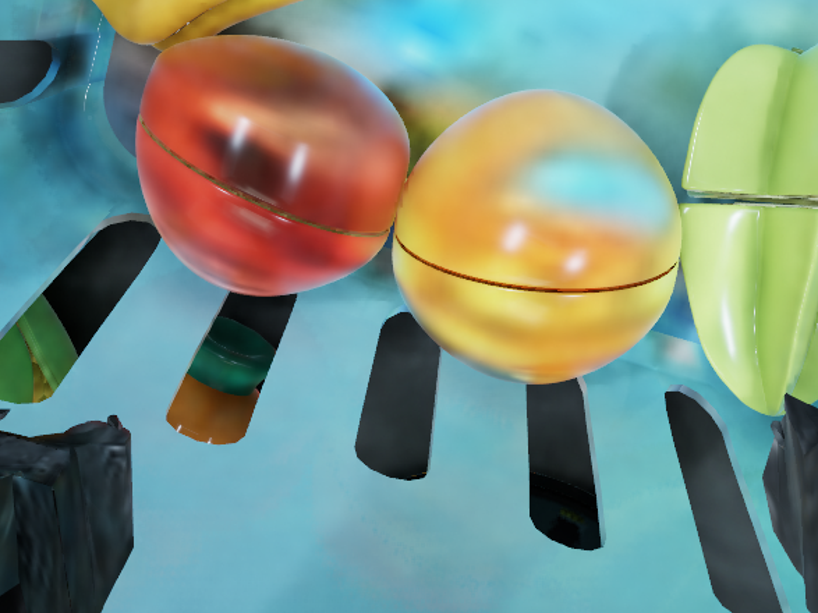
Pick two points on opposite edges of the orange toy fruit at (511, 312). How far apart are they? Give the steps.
Physical span ≈ 4.8 cm
Opposite edges: (404, 302), (651, 326)
Span in pixels = √((651 − 404)² + (326 − 302)²) = 248 px
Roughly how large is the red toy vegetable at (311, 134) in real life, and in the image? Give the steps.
Physical span ≈ 5.2 cm
Opposite edges: (150, 70), (406, 172)
Span in pixels = √((406 − 150)² + (172 − 70)²) = 276 px
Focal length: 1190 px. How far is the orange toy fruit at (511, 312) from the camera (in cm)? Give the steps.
Depth = focal length × physical span / span in pixels = 1190 × 4.8 / 248 = 23.0 cm
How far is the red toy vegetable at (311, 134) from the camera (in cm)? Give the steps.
Depth = focal length × physical span / span in pixels = 1190 × 5.2 / 276 = 22.4 cm
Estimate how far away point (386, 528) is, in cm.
19.4
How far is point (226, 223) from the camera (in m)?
0.218
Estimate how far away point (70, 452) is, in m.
0.107
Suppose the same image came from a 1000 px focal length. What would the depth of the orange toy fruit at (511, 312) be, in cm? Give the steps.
Depth = focal length × physical span / span in pixels = 1000 × 4.8 / 248 = 19.4 cm
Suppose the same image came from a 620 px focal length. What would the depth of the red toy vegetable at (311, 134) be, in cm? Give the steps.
Depth = focal length × physical span / span in pixels = 620 × 5.2 / 276 = 11.7 cm
